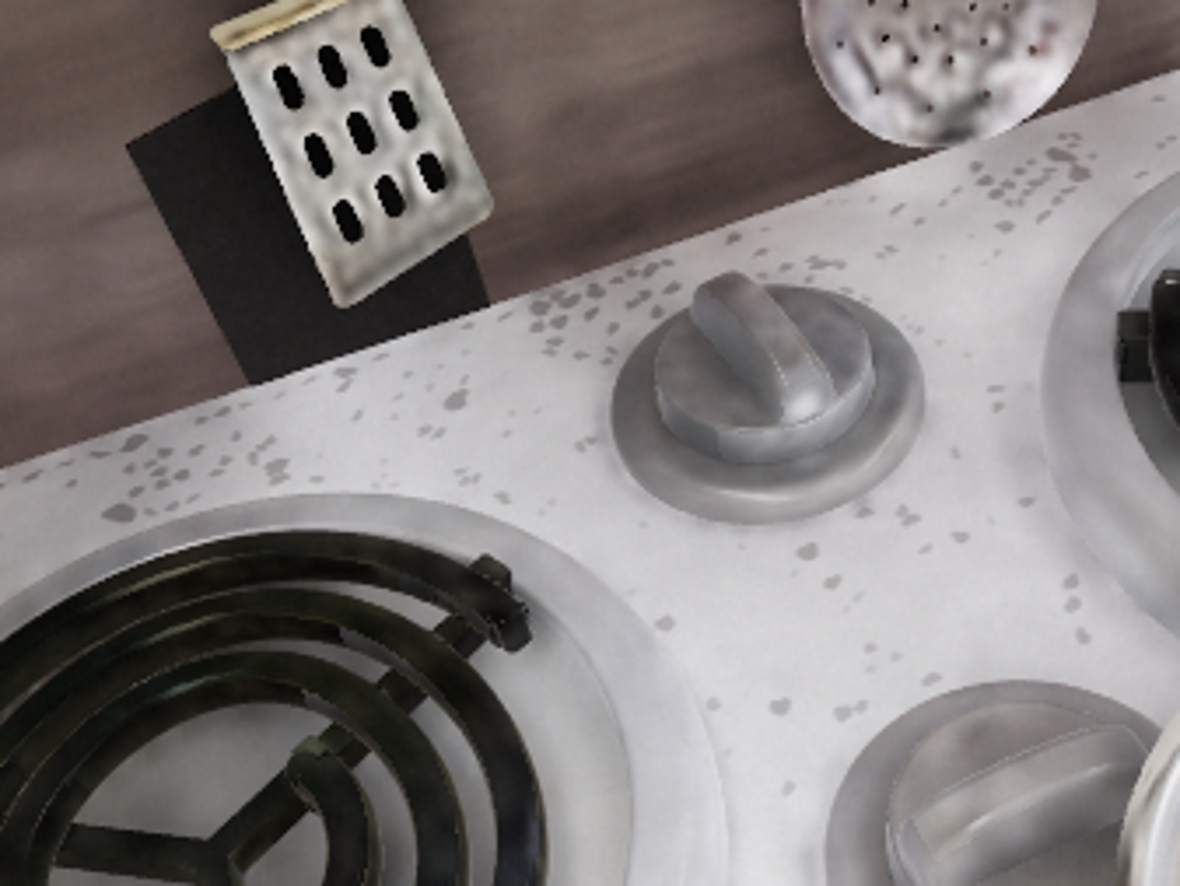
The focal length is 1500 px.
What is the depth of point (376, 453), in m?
0.26
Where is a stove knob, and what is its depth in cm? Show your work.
Pixel: (810, 362)
Endpoints: (658, 347), (868, 400)
Size in the image = √((868 − 658)² + (400 − 347)²) = 217 px
Real size ≈ 3.7 cm
Distance from the camera = focal length × real size / size in the image = 1500 × 3.7 / 217 = 25.6 cm
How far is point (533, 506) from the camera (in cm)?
25.0
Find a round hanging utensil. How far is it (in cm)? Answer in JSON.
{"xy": [887, 68], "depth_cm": 25.3}
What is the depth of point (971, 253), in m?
0.28
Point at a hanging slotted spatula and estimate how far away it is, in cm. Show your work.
Pixel: (323, 106)
Endpoints: (273, 170), (444, 92)
Size in the image = √((444 − 273)² + (170 − 92)²) = 188 px
Real size ≈ 2.9 cm
Distance from the camera = focal length × real size / size in the image = 1500 × 2.9 / 188 = 23.1 cm
